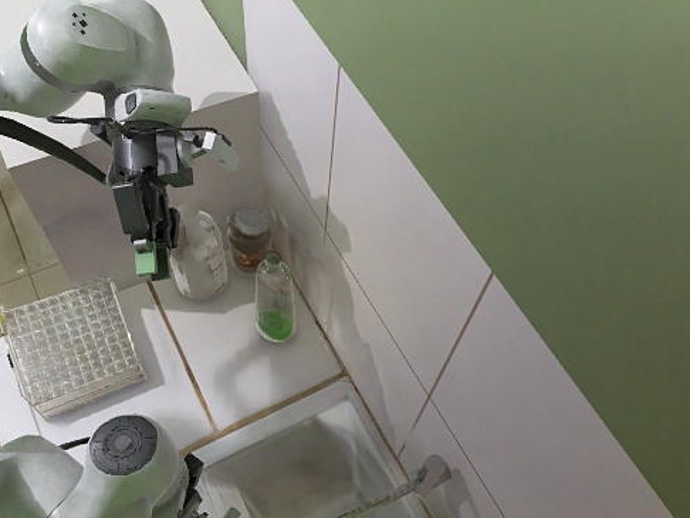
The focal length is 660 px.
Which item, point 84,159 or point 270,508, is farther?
point 270,508

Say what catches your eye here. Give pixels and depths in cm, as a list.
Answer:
- translucent bottle [203,256]: 114.0 cm
- green bottle [283,320]: 115.3 cm
- chrome tap [433,463]: 84.3 cm
- small jar [252,259]: 124.0 cm

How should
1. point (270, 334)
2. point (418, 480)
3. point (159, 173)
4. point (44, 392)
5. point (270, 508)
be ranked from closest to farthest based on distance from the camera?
1. point (159, 173)
2. point (418, 480)
3. point (44, 392)
4. point (270, 334)
5. point (270, 508)

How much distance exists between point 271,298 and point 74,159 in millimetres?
367

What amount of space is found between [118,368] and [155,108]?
51.4 cm

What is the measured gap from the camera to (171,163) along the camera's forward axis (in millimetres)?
800

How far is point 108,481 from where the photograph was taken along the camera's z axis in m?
0.68

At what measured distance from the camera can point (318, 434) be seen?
1.21m

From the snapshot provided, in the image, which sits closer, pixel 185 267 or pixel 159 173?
pixel 159 173

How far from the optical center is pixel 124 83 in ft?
2.66

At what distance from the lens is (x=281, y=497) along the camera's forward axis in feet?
4.21

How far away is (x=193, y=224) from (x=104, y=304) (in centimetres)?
22.6

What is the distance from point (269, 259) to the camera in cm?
105.3

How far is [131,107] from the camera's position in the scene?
780mm

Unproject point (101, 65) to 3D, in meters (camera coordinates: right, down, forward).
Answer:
(-0.284, -0.225, 0.781)

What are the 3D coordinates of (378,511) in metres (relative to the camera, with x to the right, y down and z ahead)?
(0.065, 0.495, 1.268)

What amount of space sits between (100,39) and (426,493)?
66.9 cm

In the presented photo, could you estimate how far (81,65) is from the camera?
2.516 feet
